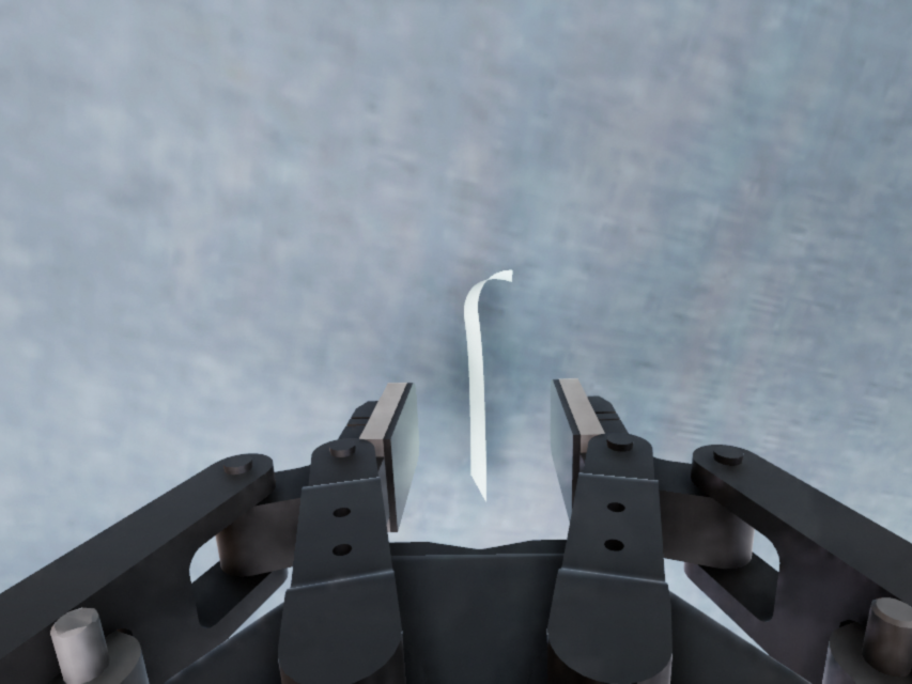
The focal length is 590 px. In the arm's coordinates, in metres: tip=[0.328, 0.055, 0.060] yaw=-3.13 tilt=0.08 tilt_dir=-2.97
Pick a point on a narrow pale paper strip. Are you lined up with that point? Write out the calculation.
Narrow pale paper strip: pixel (478, 395)
Where the gripper would land: (476, 387)
Offset right in the image ~ 0.001 m
Offset up in the image ~ -0.002 m
Image right, in the arm's axes = (cos(yaw), sin(yaw)) = (cos(-3.13), sin(-3.13)) = (-1.000, -0.012)
Image up, in the arm's axes = (-sin(yaw), cos(yaw)) = (0.012, -1.000)
Move = offset right * image right + offset up * image up = 0.001 * (-1.000, -0.012) + (-0.002) * (0.012, -1.000) = (-0.001, 0.002) m
Target = tip + move = (0.328, 0.055) + (-0.001, 0.002) = (0.327, 0.057) m
Length of the move = sqrt((-0.001)**2 + 0.002**2) = 0.002 m
Lined up (within 0.02 m)? 0.002 < 0.02, so yes
